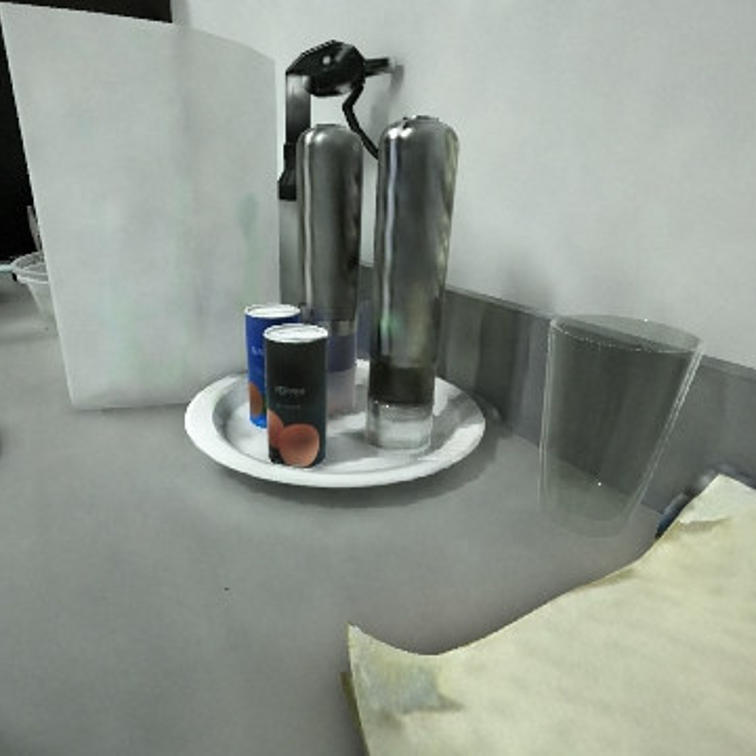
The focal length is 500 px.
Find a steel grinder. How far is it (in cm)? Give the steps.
Pixel: (320, 223)
Opposite edges: (298, 268), (358, 268)
Apparent size = 358 − 298 = 60 px
Actual size ≈ 4.6 cm
Distance = focal length × actual size ÷ apparent size = 500 × 4.6 ÷ 60 = 38.3 cm
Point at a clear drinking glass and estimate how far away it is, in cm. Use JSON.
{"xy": [605, 433], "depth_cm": 25.4}
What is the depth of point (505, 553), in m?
0.269
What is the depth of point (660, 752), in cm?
16.8
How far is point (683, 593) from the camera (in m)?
0.239
